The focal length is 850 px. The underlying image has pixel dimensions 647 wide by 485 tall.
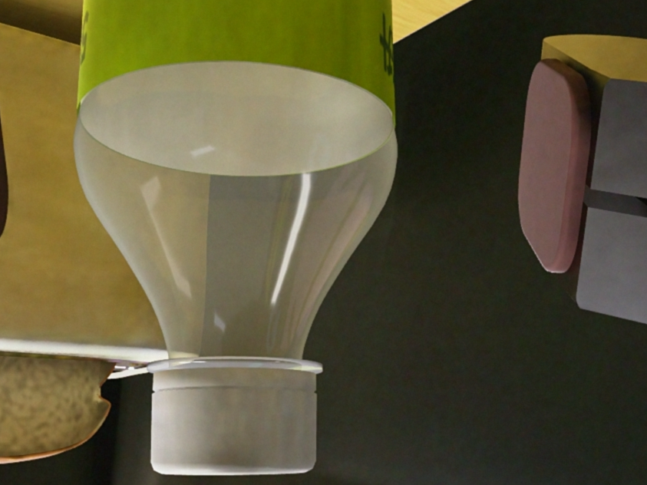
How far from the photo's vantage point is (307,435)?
15.4cm

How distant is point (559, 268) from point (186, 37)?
0.236ft

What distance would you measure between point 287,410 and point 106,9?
0.259 ft

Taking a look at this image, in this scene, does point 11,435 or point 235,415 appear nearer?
point 235,415

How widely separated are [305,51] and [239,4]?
0.045ft

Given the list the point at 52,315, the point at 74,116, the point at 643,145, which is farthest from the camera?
the point at 74,116

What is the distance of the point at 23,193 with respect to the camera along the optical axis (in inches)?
15.65

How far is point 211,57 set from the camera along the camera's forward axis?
5.63 inches

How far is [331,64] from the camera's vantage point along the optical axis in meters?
0.149

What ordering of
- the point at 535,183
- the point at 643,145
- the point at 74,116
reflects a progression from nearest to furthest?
the point at 643,145 → the point at 535,183 → the point at 74,116

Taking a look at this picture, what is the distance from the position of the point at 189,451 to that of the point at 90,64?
72mm

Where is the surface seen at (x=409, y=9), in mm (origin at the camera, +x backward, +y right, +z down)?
(-419, 42, -114)

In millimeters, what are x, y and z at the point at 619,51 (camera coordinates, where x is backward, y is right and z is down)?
(-134, 47, -30)

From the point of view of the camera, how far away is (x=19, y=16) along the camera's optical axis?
16.77 inches

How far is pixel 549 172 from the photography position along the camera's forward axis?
12.8 cm

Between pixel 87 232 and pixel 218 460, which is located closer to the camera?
pixel 218 460

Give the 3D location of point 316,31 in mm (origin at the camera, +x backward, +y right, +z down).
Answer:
(-149, -1, -37)

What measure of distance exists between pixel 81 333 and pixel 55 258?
0.037m

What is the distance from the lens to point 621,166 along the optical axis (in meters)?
0.113

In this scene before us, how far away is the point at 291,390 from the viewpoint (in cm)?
15.1

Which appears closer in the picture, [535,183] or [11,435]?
[535,183]

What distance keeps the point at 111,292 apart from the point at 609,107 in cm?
33.4

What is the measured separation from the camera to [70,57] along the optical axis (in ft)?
1.387
